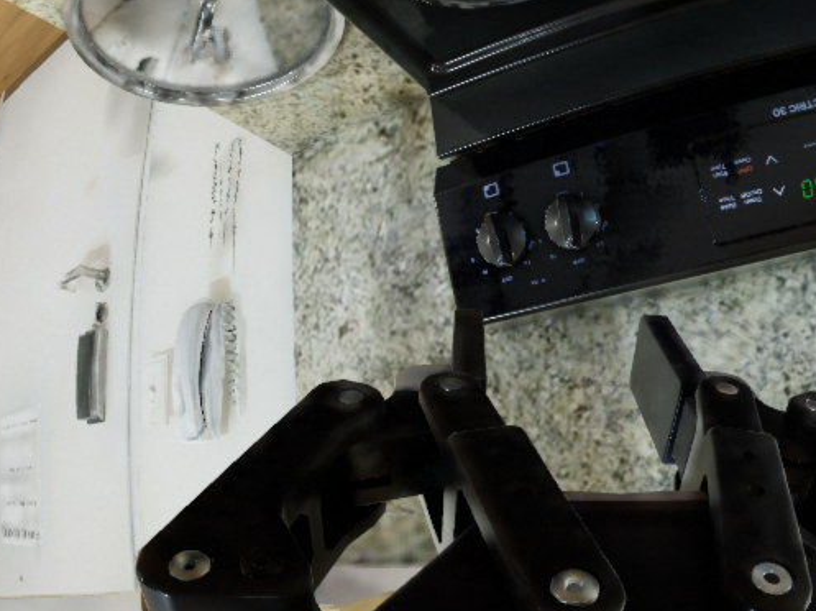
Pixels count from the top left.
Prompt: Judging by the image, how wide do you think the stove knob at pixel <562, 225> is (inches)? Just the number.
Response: 2.0

